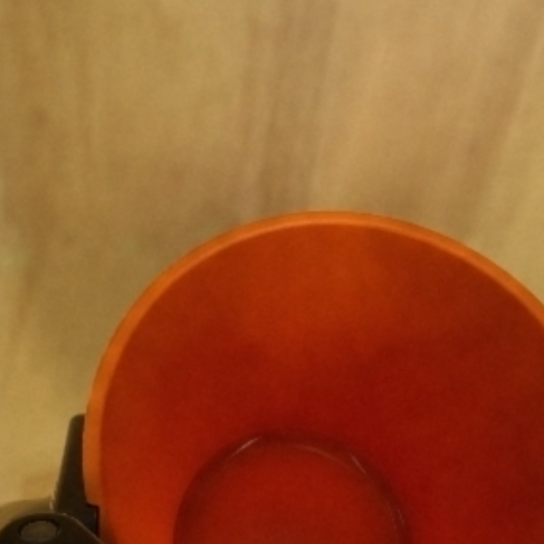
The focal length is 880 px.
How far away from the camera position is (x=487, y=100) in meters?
0.21

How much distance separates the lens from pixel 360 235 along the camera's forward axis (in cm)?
14.9

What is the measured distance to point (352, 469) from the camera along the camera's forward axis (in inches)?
8.28

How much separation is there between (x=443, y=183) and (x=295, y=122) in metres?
0.04

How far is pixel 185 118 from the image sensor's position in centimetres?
19.8

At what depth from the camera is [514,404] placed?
0.506ft

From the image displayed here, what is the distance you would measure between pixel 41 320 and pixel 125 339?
0.10 meters

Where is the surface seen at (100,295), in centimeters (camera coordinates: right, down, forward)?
(-4.4, 0.6, 22.0)

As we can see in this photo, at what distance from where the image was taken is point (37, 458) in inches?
9.71

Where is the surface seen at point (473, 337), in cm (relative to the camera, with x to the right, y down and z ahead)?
(3.5, 1.1, 15.6)

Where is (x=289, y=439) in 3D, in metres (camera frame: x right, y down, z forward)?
(0.004, 0.040, 0.212)

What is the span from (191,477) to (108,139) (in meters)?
0.08

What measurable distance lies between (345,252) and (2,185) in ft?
0.30

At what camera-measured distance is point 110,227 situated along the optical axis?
210mm

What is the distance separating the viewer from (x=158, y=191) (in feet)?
0.68

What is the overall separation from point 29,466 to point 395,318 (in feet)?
0.43

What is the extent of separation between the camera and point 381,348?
6.86 inches
